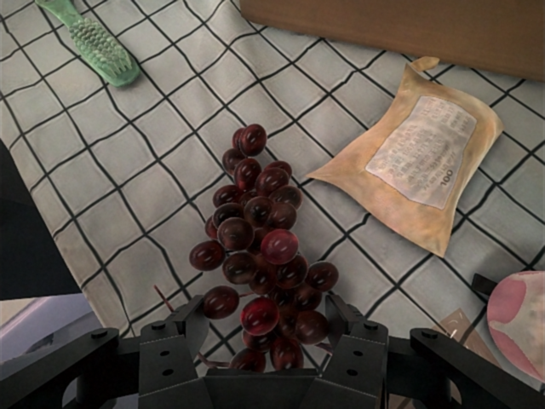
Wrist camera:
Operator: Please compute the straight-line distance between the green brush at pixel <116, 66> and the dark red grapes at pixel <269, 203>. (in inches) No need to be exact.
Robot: 8
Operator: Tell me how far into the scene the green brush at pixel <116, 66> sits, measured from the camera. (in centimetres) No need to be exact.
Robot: 21
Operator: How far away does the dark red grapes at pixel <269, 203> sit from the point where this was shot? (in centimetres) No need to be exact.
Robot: 12
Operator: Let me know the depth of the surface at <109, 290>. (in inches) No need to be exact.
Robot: 7
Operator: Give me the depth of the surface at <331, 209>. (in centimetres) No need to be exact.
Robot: 18
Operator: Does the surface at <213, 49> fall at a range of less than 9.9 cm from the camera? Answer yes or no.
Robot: no
